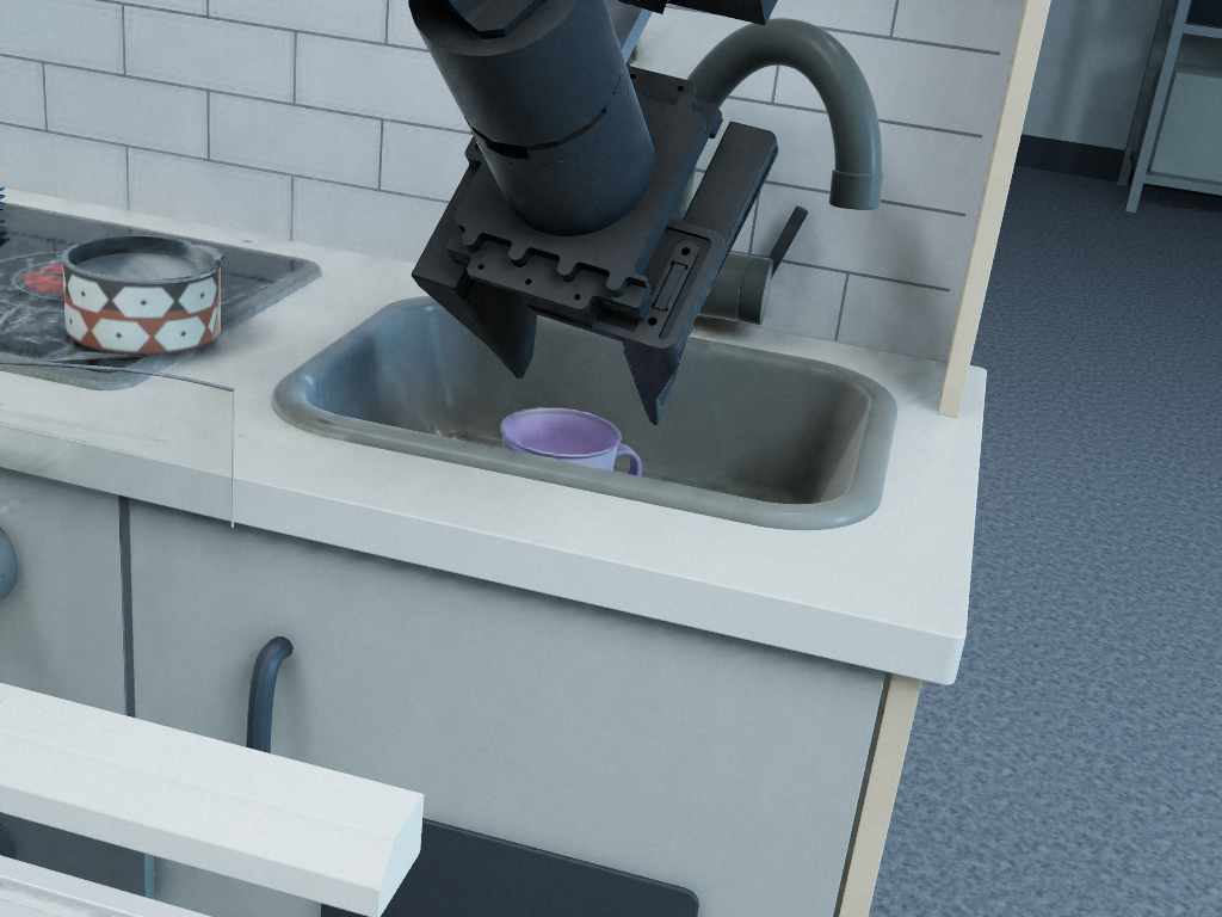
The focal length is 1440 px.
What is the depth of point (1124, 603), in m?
1.898
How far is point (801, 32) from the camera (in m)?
0.604
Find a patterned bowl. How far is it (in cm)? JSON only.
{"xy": [136, 317], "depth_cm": 57.8}
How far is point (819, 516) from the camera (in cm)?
51.6
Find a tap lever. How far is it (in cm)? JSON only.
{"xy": [757, 275], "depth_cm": 67.2}
